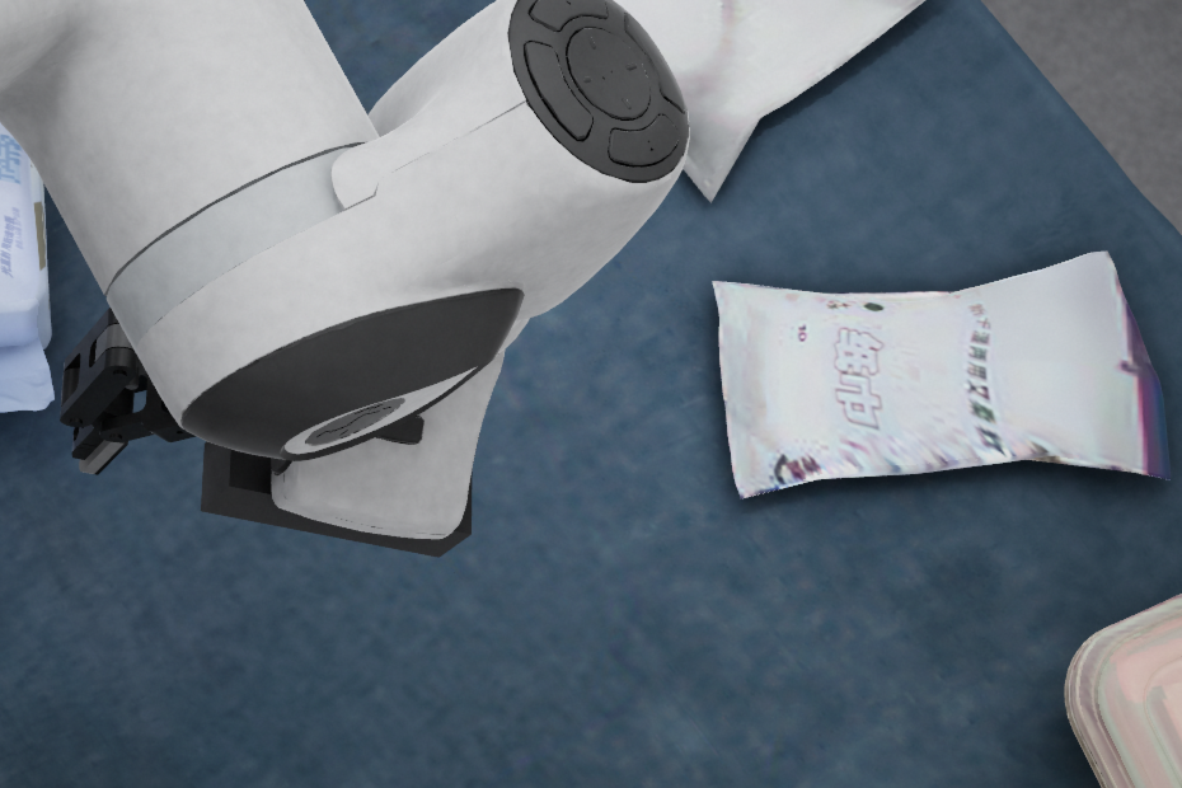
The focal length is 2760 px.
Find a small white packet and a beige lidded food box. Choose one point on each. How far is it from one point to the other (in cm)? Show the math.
Small white packet: at (1045, 384), depth ≈ 135.3 cm
Beige lidded food box: at (1070, 716), depth ≈ 128.5 cm
Offset across the image ≈ 15.5 cm
Depth offset = 135.3 - 128.5 = 6.8 cm
Straight-line distance = √(offset across the image² + depth offset²) = √(15.5² + 6.8²) = 16.9 cm
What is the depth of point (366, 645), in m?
1.299
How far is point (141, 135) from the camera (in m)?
0.791
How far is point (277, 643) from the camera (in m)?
1.293
